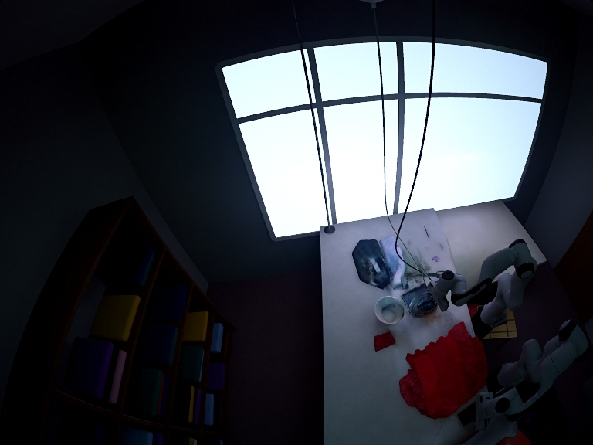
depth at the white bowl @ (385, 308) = 5.2 feet
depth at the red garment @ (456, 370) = 3.8 feet
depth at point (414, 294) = 5.3 feet
